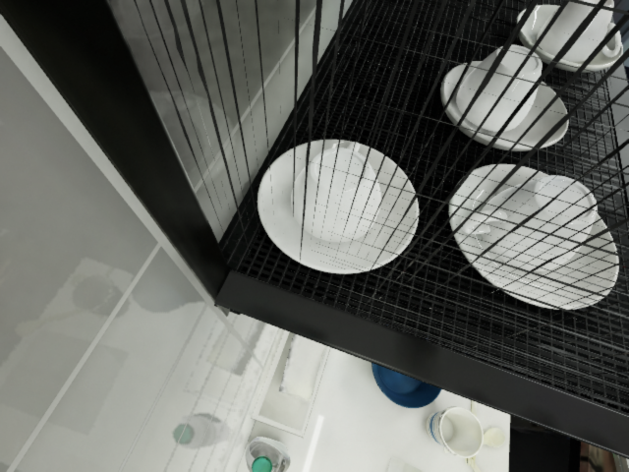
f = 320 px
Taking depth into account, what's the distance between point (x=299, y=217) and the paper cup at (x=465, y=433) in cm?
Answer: 74 cm
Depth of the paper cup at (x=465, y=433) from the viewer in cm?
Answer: 69 cm
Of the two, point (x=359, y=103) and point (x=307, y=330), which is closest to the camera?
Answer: Point (x=307, y=330)
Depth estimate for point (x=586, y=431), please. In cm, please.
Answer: 18 cm
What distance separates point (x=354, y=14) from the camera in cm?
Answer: 39 cm
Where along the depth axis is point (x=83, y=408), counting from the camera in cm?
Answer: 14 cm
